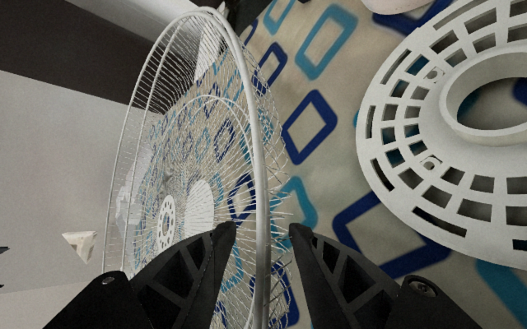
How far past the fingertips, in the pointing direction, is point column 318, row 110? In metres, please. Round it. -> 0.06 m along the approach axis.
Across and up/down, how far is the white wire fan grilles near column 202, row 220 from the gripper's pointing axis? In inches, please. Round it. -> It's 3 in left and 3 in down in the gripper's frame.
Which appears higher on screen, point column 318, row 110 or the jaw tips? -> Point column 318, row 110 is higher in the photo.
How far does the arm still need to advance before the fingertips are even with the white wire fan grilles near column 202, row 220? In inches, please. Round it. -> Something like 6 in.
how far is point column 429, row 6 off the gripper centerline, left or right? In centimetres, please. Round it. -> Just about 9 cm right.
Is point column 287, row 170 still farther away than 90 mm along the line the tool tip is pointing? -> No
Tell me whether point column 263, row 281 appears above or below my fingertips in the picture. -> In the picture, point column 263, row 281 is below the fingertips.
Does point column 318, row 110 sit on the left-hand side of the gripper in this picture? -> No
